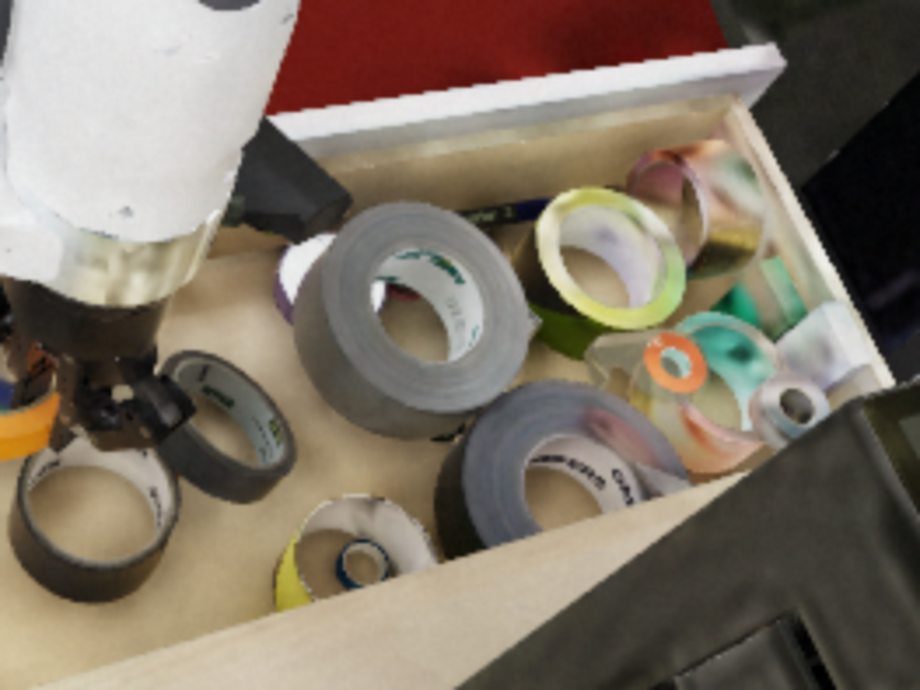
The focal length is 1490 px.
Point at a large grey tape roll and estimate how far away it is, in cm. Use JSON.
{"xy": [484, 348], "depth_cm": 91.3}
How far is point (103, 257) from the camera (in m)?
0.550
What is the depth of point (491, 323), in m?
0.921
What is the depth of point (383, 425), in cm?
90.6
